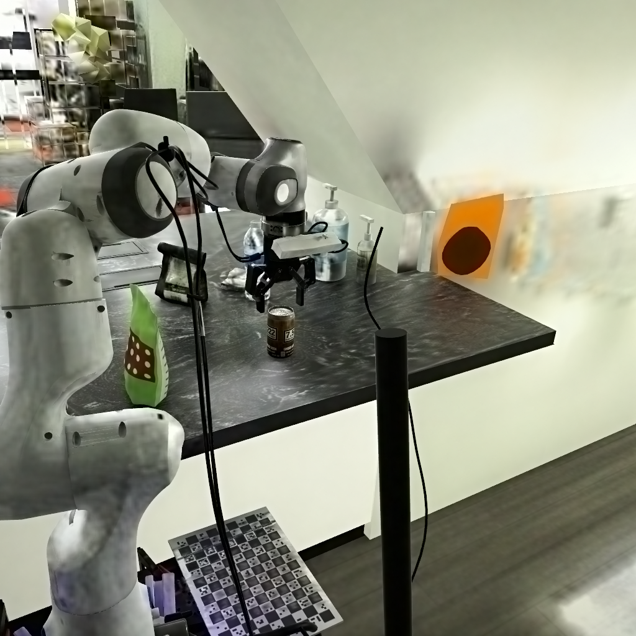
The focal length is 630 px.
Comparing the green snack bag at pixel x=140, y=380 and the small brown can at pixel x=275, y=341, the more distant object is the small brown can.
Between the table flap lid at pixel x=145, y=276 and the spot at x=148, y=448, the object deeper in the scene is the table flap lid at pixel x=145, y=276.
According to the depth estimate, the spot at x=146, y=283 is 67.2 inches from the camera.
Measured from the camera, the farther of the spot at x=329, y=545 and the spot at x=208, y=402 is the spot at x=329, y=545.
